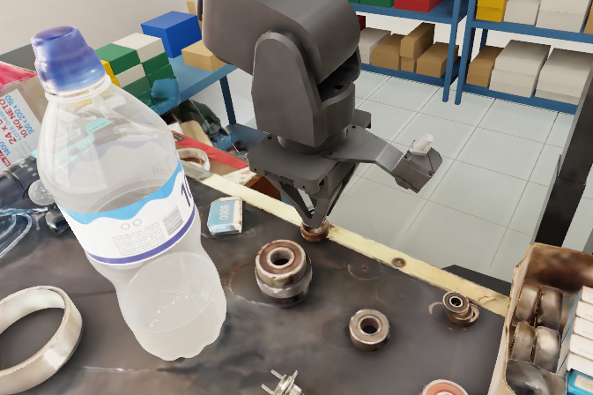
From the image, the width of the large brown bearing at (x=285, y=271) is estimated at 0.046 m.
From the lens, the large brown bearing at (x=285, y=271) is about 0.392 m away.
